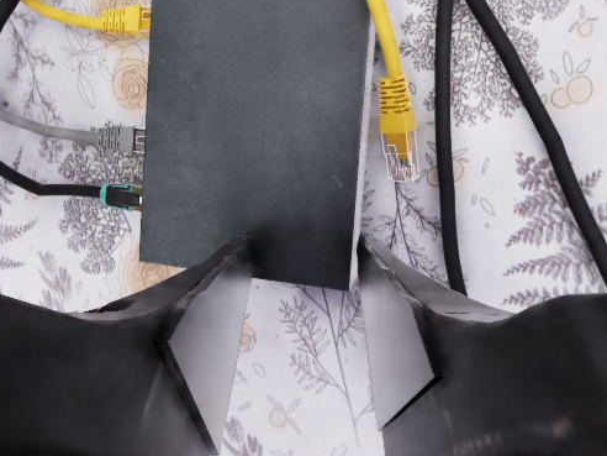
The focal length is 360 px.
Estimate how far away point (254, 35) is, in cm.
15.0
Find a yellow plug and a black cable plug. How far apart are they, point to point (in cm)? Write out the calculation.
Yellow plug: pixel (391, 105), depth: about 14.4 cm
Black cable plug: pixel (130, 199), depth: about 16.9 cm
Gap across the image: about 12.5 cm
Depth gap = 16.9 - 14.4 = 2.5 cm
Distance = sqrt(gap across the image^2 + depth gap^2) = sqrt(12.5^2 + 2.5^2) = 12.7 cm
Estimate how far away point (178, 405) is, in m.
0.076
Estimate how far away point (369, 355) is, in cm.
12.0
